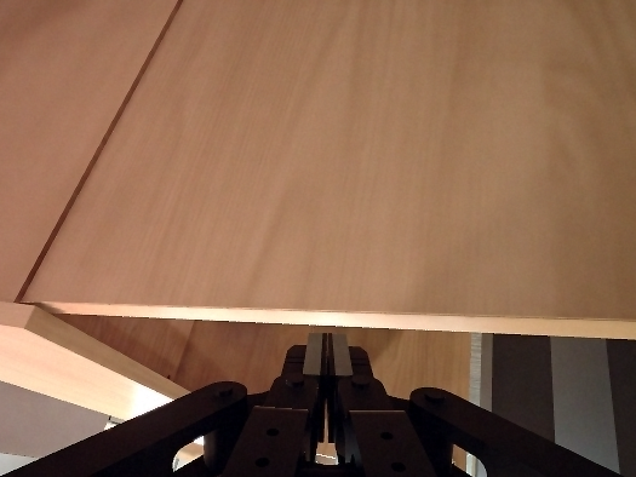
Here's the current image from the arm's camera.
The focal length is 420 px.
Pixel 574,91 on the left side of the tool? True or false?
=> False.
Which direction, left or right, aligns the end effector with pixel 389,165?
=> Right.
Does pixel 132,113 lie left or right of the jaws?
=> Left.
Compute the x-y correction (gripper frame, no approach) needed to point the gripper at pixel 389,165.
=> 3.6 cm to the right, 7.2 cm up.
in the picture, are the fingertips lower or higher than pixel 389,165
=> Lower.
